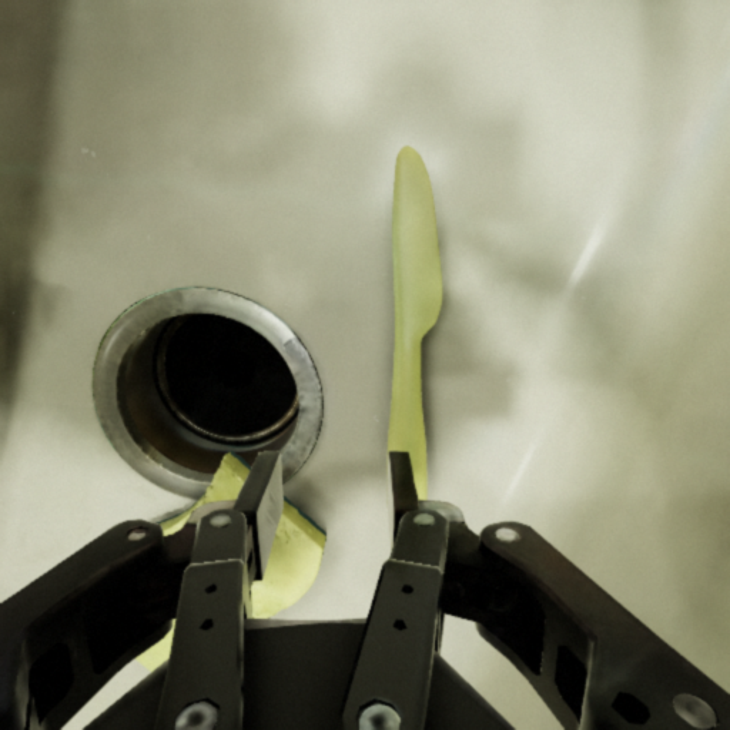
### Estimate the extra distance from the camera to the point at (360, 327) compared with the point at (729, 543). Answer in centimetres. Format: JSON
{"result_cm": 8.3}

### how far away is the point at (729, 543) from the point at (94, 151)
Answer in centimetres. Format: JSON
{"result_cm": 27.4}

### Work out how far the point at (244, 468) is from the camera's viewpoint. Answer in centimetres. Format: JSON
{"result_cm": 26.0}

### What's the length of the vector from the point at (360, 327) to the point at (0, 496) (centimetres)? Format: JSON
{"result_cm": 20.7}

